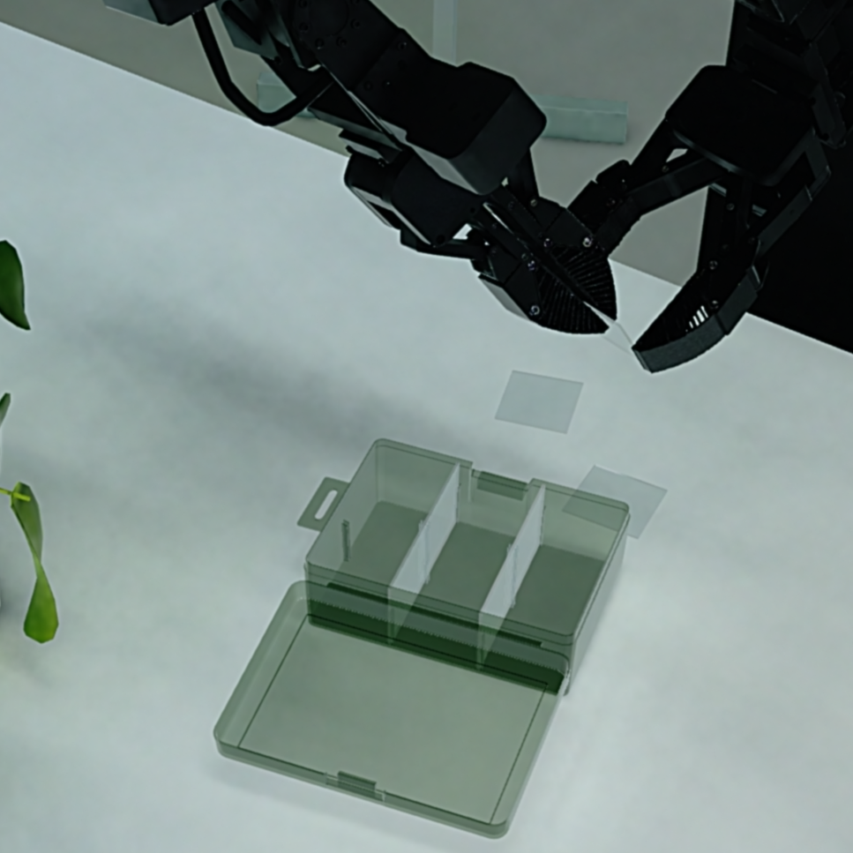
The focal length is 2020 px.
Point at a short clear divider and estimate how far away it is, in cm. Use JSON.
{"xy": [518, 403], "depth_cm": 129.0}
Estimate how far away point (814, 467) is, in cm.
126.5
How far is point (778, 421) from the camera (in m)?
1.295
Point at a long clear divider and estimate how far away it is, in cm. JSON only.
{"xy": [422, 553], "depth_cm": 115.0}
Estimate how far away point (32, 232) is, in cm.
139.8
